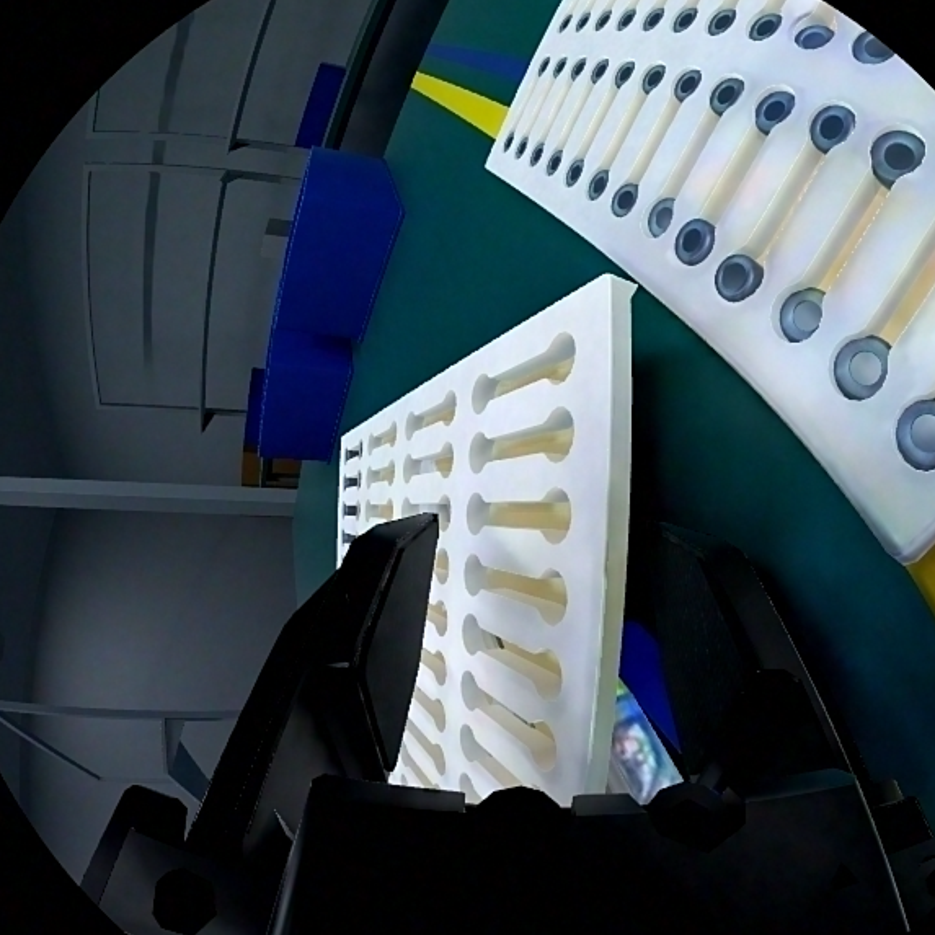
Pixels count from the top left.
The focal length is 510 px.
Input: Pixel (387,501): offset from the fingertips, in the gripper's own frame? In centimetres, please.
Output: 5.9 cm left, then 4.4 cm down, then 8.4 cm forward
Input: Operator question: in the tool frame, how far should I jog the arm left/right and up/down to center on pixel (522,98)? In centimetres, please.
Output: 0.6 cm left, then 11.9 cm up
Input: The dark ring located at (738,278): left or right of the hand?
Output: Right
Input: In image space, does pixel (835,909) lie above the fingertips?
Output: No
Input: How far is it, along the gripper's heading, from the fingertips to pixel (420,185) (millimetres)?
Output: Approximately 270 mm
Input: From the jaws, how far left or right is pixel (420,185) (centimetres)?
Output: 7.5 cm left
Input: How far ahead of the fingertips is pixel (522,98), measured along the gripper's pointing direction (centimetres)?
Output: Approximately 13.0 cm
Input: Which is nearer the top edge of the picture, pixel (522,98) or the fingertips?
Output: Pixel (522,98)
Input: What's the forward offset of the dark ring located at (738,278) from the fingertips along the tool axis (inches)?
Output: Approximately 0.2 in
